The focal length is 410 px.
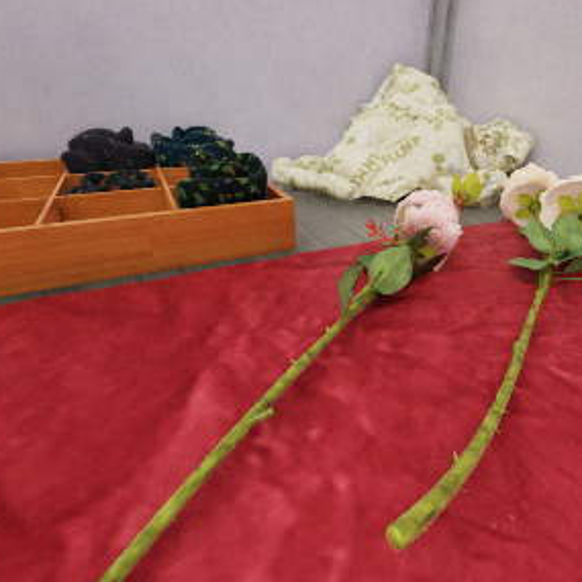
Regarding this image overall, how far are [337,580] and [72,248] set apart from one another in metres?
0.25

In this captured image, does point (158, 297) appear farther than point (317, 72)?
No

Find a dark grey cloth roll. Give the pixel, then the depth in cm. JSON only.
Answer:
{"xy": [86, 150], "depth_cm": 42.2}

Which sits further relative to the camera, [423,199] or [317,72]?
[317,72]

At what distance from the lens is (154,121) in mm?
507

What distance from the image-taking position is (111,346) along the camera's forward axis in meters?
0.23

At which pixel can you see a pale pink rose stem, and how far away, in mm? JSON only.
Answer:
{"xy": [425, 217], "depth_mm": 271}

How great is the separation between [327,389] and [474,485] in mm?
69

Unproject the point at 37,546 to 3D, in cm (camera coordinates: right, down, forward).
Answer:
(-7.3, 7.4, 13.8)

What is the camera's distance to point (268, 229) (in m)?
0.32

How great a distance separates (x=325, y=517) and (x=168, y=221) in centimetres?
22.1

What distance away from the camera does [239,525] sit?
0.14m

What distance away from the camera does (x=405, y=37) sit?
548 mm

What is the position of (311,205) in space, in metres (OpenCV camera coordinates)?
(0.028, -0.102, 0.456)

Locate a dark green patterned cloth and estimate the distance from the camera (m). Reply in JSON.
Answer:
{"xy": [223, 184], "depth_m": 0.303}

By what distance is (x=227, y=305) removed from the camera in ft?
0.85

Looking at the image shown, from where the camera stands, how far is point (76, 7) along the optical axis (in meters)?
0.43

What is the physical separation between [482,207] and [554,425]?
325mm

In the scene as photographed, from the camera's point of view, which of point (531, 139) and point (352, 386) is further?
point (531, 139)

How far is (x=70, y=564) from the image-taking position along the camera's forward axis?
13.1 centimetres

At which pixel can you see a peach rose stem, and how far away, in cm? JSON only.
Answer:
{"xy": [527, 197], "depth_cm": 34.7}
